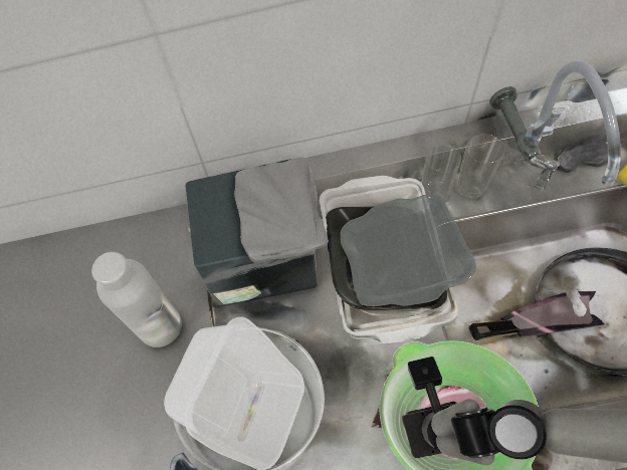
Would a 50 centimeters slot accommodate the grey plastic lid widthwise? yes
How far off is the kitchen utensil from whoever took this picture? That's 112.3 centimeters.
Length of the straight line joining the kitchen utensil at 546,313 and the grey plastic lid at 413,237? Close to 35.5 centimeters.
